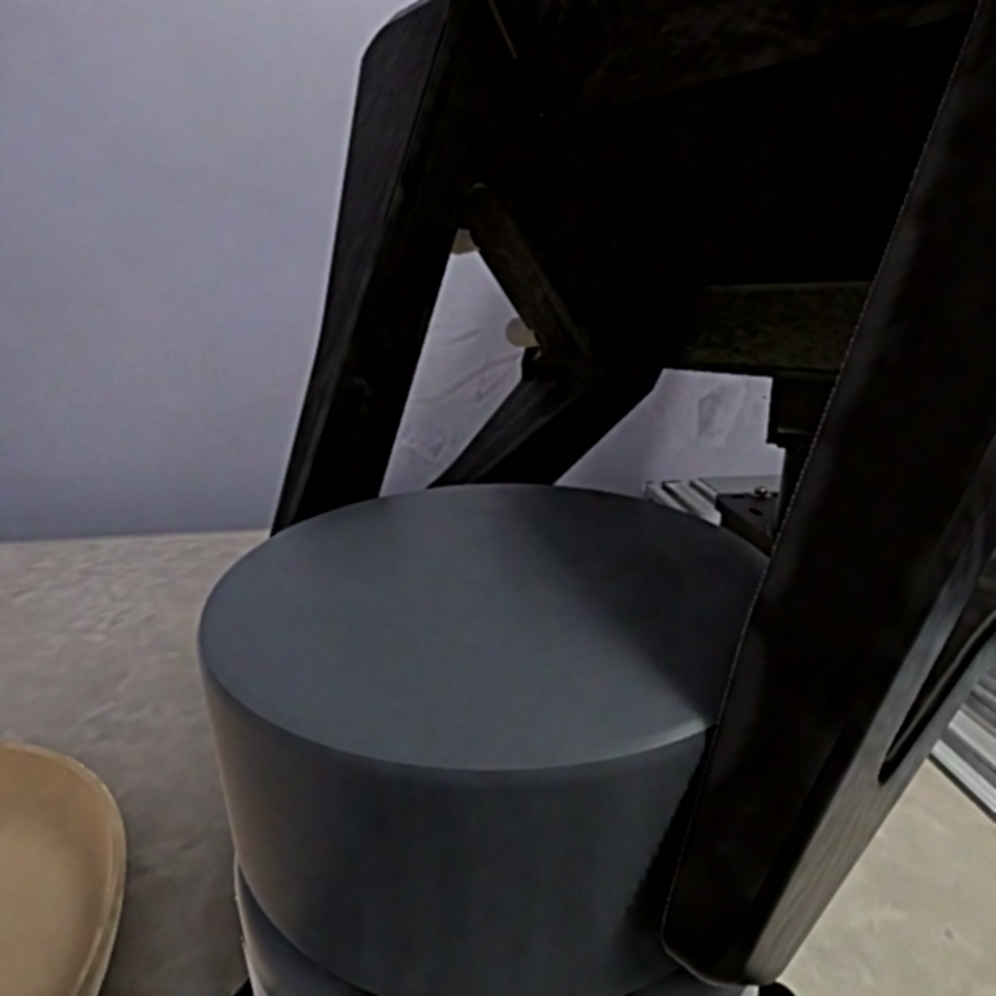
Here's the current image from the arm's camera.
Which direction, left or right, aligns the end effector with the point at [0, 951]? Answer in JSON.

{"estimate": "left"}

Horizontal and vertical move so the jaws point at the point at [827, 326]? Measure in cm. Answer in JSON. Count right and down as positive.

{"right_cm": 4.3, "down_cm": -8.9}

Which direction, left or right, aligns the end effector with the point at [838, 33]? Answer in JSON.

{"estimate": "right"}

